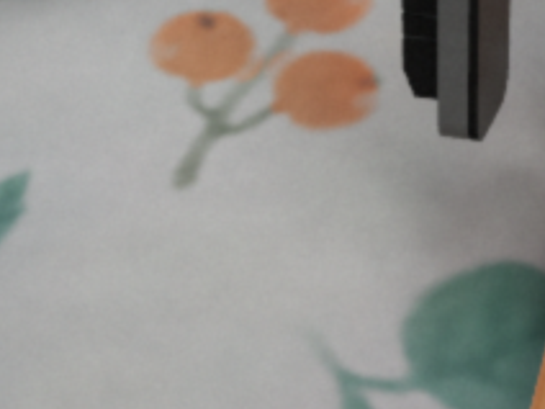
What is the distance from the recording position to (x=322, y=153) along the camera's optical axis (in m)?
0.342

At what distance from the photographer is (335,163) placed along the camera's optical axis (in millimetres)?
340

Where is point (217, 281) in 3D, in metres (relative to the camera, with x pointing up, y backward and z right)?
(-0.013, -0.328, -0.009)

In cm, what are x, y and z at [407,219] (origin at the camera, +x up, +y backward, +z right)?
(-0.3, -32.9, 2.3)

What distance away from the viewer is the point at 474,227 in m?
0.326

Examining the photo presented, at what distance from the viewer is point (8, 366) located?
323mm

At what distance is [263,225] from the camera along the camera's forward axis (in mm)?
334

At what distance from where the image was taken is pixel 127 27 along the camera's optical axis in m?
0.370

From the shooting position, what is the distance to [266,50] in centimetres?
36.0

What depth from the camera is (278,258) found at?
32.9 cm

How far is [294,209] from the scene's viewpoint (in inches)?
13.19
